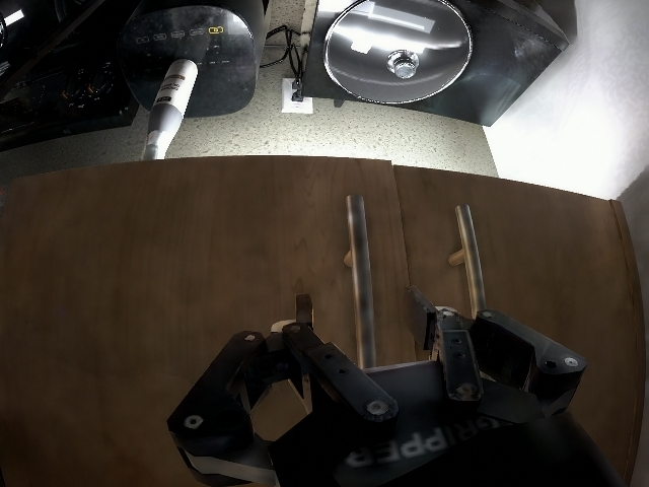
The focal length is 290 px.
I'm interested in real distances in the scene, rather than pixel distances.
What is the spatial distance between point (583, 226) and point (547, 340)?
0.319 meters

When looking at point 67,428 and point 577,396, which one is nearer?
point 67,428

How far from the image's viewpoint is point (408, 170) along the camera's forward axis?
250 millimetres

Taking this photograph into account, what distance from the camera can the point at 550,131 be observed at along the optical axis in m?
0.471

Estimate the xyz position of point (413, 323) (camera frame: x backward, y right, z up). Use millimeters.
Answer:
(-148, 47, -42)

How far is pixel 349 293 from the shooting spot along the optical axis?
0.203 meters

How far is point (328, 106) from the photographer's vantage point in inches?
24.88

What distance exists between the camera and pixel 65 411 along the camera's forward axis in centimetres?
14.0

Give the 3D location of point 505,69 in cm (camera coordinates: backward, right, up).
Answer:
(-44.0, 36.3, 34.9)

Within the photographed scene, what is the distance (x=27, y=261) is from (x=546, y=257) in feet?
1.662

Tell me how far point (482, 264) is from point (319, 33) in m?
0.424

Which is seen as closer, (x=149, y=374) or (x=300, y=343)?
(x=300, y=343)

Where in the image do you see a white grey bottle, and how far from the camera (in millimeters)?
(159, 121), 344 millimeters

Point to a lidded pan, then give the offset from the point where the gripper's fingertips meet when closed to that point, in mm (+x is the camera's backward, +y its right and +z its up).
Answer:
(418,41), offset (-211, 133, 360)

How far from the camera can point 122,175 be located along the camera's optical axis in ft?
0.670

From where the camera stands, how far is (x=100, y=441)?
14.0 centimetres

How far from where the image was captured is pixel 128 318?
17.4 centimetres

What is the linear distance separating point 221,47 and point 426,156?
0.488 m

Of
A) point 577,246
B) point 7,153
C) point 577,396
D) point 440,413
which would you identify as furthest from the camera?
point 7,153
